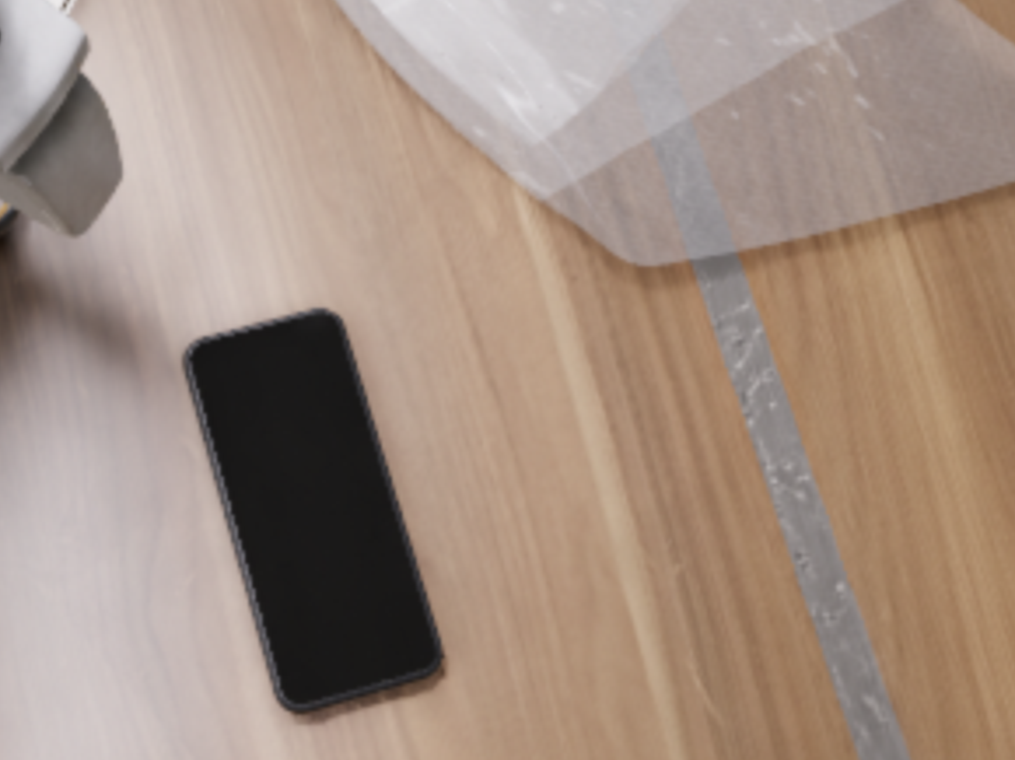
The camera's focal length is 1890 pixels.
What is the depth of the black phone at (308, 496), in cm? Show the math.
Actual size ≈ 17.6 cm
Edge pixels: (259, 322), (365, 696)
Size in the image = sqrt((365 - 259)^2 + (696 - 322)^2) = 389 px
Depth = focal length * actual size / size in the image = 1890 * 17.6 / 389 = 85.5 cm
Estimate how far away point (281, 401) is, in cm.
84.8
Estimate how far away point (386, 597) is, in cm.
82.6
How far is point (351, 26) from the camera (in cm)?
91.4
